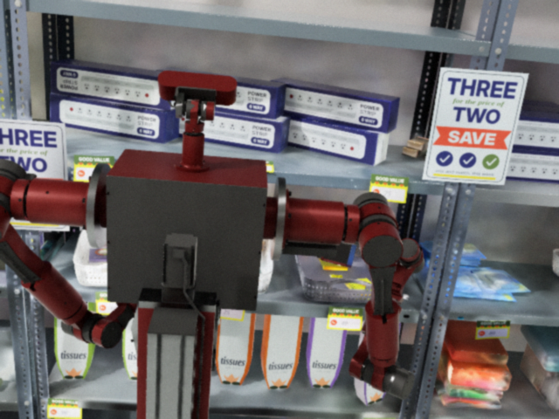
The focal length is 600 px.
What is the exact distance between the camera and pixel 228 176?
1.173 meters

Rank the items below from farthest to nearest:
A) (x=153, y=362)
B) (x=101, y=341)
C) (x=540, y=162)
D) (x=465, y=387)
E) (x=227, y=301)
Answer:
(x=465, y=387) → (x=540, y=162) → (x=101, y=341) → (x=227, y=301) → (x=153, y=362)

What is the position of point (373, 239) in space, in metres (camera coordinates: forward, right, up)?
(1.178, 0.186, -0.060)

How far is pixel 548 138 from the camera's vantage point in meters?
1.645

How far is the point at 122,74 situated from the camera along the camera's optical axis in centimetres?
166.1

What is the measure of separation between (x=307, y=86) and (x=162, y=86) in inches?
25.52

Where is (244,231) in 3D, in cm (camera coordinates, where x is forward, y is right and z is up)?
(116.4, -6.9, -4.4)

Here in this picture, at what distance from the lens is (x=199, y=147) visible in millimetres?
1174

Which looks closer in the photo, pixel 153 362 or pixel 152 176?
pixel 153 362

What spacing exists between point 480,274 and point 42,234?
140.4 centimetres

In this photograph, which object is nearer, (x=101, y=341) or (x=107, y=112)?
(x=101, y=341)

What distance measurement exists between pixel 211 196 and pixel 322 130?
26.65 inches

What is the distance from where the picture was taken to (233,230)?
1.162 metres

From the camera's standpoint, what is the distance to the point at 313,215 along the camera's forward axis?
1.217 metres

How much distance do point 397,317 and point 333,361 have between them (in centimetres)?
65.0

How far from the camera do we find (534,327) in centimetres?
203.0

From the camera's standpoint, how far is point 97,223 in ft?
3.863
